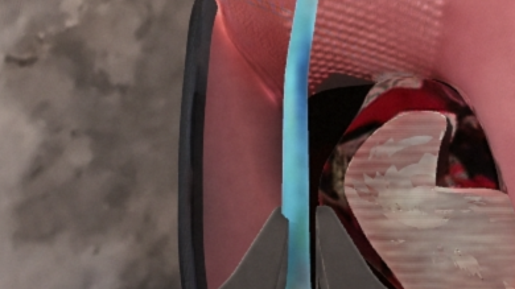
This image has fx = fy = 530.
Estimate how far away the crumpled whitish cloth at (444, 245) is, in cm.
56.1
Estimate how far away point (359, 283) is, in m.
0.081
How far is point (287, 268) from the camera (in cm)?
10.1
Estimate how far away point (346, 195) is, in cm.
59.9
